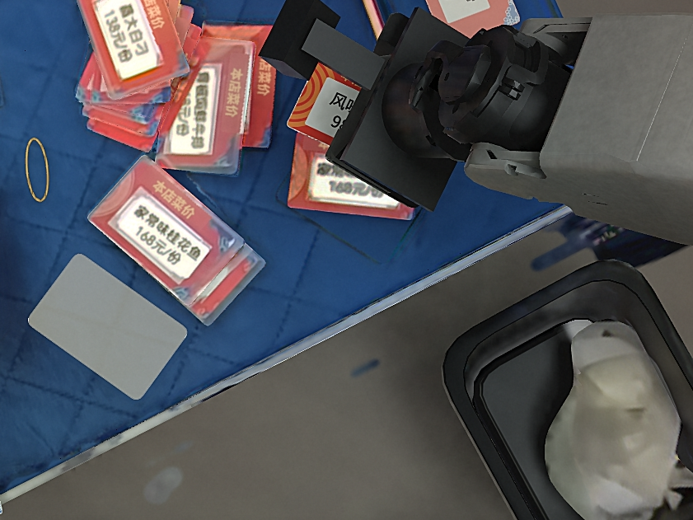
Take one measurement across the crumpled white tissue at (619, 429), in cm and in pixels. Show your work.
Real size ~ 13.5 cm
Opposite edges: (544, 458), (675, 409)
Size in the image = sqrt((675 - 544)**2 + (458 - 409)**2) = 140 px
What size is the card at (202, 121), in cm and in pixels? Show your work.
Real size ~ 9.5 cm
Opposite edges: (196, 171), (213, 37)
Size in the image = sqrt((213 - 196)**2 + (171 - 37)**2) = 135 px
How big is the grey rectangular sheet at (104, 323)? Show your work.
Real size ~ 9.5 cm
Opposite edges: (51, 286), (164, 366)
Size in the image = sqrt((164 - 51)**2 + (366 - 286)**2) = 138 px
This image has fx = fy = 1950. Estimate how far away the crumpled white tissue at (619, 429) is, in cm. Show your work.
Distance from the camera = focal length * real size / size in the image = 1950 * 13.5 / 140 = 188.0 cm
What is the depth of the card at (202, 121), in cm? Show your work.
Distance from the camera = focal length * real size / size in the image = 1950 * 9.5 / 135 = 137.2 cm
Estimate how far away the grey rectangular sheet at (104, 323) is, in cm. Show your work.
Distance from the camera = focal length * real size / size in the image = 1950 * 9.5 / 138 = 134.2 cm
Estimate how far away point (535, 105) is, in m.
1.012
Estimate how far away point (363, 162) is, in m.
1.133
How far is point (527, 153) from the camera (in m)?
0.995
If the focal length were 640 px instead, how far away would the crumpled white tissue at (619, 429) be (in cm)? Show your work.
Distance from the camera = focal length * real size / size in the image = 640 * 13.5 / 140 = 61.7 cm
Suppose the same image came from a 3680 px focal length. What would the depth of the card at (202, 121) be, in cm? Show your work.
Distance from the camera = focal length * real size / size in the image = 3680 * 9.5 / 135 = 259.0 cm
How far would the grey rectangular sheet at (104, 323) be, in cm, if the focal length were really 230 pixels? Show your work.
Distance from the camera = focal length * real size / size in the image = 230 * 9.5 / 138 = 15.8 cm
